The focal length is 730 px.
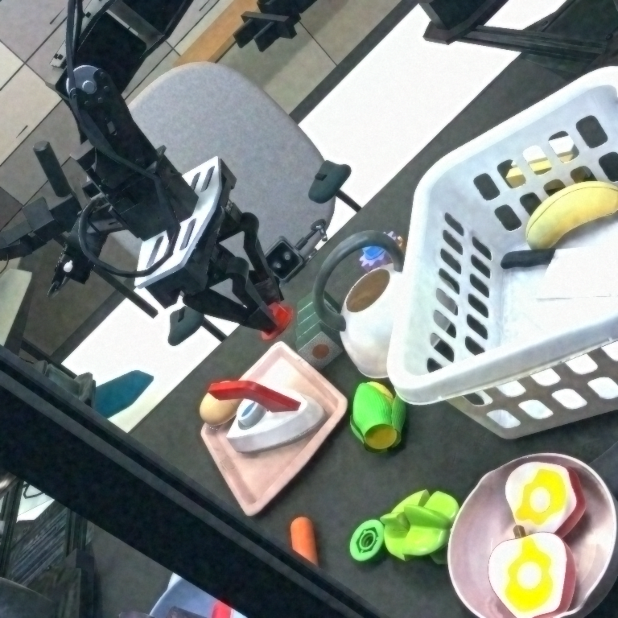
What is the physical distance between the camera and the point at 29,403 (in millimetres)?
190

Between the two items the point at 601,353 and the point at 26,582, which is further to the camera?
the point at 26,582

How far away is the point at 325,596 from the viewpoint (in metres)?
0.246

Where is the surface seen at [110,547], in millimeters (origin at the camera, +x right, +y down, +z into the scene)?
(-238, 286, 879)

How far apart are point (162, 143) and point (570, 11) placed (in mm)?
871

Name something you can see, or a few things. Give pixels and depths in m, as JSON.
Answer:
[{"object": "bright green toy", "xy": [429, 517], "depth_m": 0.501}, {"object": "toy apple", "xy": [544, 559], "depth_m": 0.439}, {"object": "white toy iron", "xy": [278, 425], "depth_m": 0.735}, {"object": "white kettle", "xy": [356, 319], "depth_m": 0.687}, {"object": "white basket", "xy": [555, 363], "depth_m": 0.435}, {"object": "toy cleaver", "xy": [588, 266], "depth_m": 0.599}]

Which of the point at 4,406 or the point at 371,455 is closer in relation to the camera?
the point at 4,406

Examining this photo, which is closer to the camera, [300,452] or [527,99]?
[300,452]

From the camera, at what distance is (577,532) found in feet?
1.526

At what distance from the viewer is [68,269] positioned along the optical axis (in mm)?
536

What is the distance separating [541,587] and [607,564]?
44 millimetres

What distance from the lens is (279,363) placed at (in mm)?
874

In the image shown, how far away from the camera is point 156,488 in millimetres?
210

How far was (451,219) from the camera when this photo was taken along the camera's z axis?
818mm

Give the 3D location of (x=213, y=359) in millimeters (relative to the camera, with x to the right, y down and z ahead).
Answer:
(-132, 70, 1018)

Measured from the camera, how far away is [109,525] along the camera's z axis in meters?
0.210

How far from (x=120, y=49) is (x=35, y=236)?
0.672 meters

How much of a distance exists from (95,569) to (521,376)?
63.3cm
